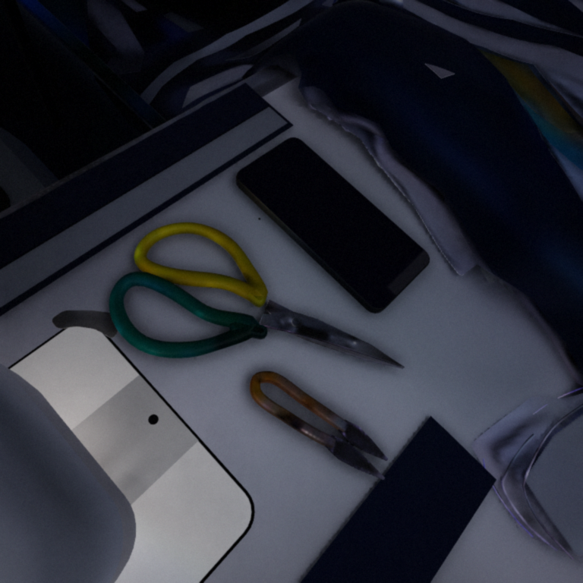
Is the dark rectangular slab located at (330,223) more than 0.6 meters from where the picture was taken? No
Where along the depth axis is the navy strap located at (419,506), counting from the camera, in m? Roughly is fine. 0.28 meters
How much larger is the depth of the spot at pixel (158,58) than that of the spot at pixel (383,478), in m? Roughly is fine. 0.39 meters
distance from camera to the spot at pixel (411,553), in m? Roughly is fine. 0.27 meters
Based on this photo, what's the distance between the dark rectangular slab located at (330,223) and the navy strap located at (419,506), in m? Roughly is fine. 0.21 meters
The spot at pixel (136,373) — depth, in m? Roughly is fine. 0.29 meters
